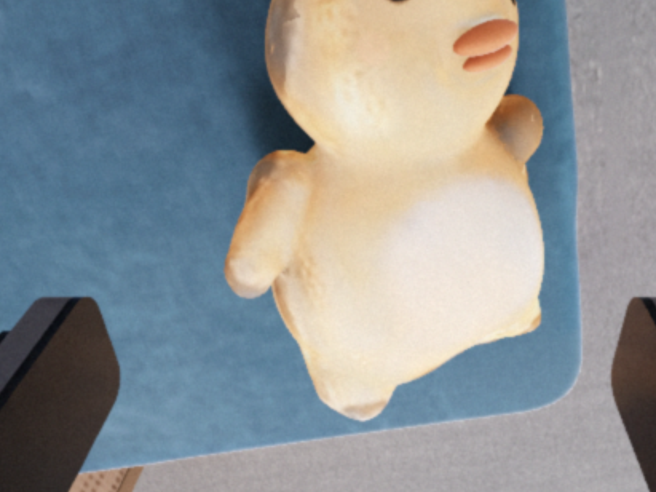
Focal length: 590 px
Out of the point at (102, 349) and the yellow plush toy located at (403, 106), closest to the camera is the point at (102, 349).
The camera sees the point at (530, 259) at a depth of 232 mm.
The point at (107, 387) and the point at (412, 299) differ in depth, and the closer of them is the point at (107, 387).
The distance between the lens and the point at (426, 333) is 225 mm.
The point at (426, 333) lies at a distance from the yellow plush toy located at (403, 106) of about 88 mm.
